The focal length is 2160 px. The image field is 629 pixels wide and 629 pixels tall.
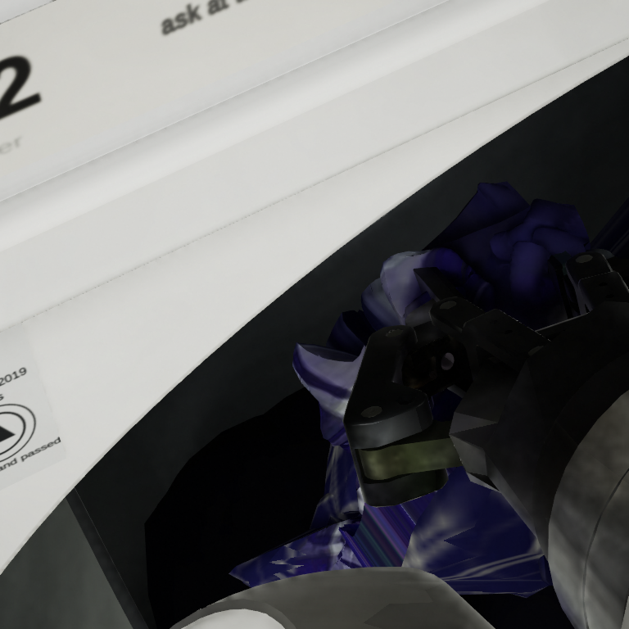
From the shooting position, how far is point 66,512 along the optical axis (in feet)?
3.112

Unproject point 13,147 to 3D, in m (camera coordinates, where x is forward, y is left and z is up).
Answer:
(0.365, 0.051, 0.028)

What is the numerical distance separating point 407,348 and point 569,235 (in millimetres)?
71

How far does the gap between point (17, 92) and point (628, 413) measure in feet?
0.609

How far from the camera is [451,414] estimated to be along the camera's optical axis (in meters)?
0.646

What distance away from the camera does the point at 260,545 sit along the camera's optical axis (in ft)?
2.963

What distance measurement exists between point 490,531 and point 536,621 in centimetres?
17.6

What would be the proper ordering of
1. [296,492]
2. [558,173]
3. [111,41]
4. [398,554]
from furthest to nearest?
[558,173], [296,492], [398,554], [111,41]

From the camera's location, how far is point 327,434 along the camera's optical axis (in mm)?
698

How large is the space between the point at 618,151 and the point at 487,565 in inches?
18.36

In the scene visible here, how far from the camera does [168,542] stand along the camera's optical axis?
924mm

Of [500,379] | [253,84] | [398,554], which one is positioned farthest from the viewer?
[398,554]

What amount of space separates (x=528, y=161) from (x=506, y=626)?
1.216 feet

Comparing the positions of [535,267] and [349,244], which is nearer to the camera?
[535,267]

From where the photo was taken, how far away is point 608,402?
50.6 cm

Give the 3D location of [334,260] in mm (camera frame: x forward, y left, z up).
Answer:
(1201, -11, 30)

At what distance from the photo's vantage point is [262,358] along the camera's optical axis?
3.842 ft

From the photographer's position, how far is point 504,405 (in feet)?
1.810

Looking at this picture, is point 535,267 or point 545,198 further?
point 545,198

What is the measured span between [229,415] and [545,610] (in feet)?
1.042

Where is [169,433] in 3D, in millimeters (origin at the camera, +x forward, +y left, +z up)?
(1138, 76, -63)

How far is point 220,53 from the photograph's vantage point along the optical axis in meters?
0.374

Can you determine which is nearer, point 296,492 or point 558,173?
point 296,492
